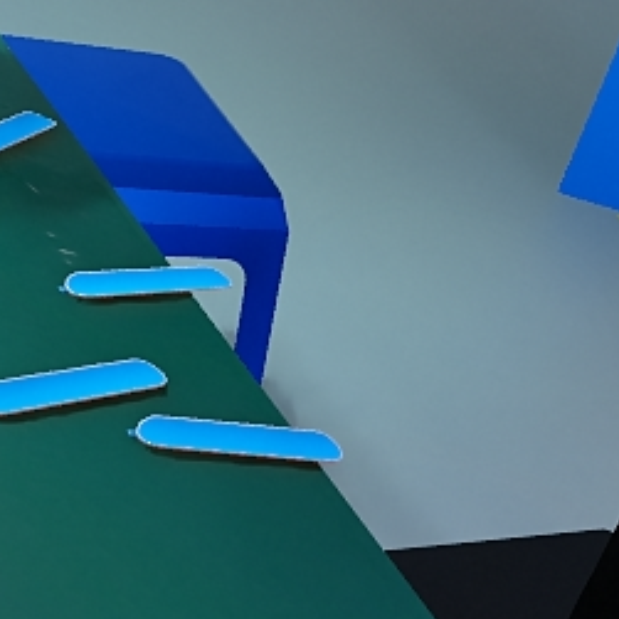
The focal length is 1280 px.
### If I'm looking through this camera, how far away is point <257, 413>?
15.1 inches.

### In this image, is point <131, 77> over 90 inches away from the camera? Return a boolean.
False

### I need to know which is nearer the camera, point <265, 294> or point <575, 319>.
Point <265, 294>.

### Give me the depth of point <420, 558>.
43.7 inches.

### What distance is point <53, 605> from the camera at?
11.5 inches.

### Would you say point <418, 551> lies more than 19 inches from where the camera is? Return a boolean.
True

